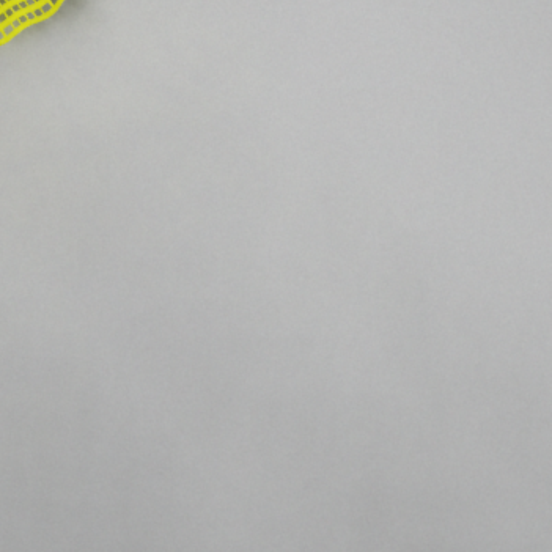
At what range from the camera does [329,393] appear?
0.287 meters

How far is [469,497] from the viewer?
0.290 m

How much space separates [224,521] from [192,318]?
0.043m

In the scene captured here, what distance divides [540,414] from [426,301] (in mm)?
36

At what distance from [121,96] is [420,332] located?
8.6 cm

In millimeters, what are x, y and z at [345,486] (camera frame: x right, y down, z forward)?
(15, 45, 283)

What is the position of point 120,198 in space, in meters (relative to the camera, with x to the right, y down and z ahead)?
(-0.034, -0.017, 0.284)

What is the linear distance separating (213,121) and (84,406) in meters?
0.072

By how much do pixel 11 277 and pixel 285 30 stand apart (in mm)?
90

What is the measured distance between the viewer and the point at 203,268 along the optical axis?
28.6 cm

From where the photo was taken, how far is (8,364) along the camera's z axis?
26.8cm

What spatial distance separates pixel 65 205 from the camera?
280 millimetres

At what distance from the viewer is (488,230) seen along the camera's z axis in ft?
1.011

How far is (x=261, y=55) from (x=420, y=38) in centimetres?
4.2

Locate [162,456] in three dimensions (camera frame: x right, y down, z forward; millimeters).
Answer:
(-24, 37, 273)

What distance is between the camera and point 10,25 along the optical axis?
28.6 cm

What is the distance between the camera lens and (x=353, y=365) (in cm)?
29.0

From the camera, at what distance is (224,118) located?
296mm
